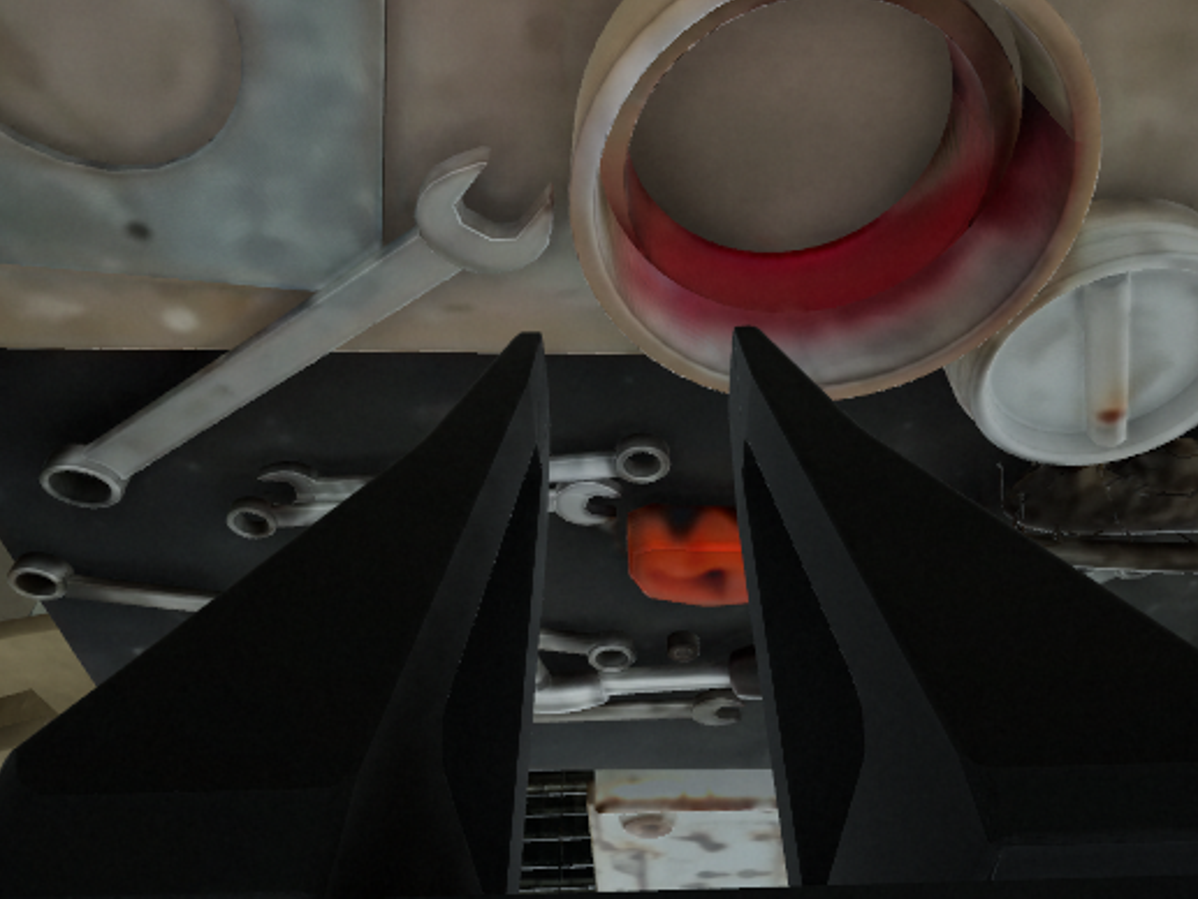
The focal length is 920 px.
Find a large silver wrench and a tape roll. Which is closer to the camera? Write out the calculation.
Large silver wrench: at (246, 378), depth ≈ 22.7 cm
Tape roll: at (1016, 242), depth ≈ 16.2 cm
Compare the depths: 16.2 < 22.7
Closer to the camera: tape roll
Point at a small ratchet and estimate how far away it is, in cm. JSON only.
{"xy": [554, 698], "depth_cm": 32.9}
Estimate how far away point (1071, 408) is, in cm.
22.5
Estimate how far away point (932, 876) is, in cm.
5.1
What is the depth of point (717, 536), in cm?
26.8
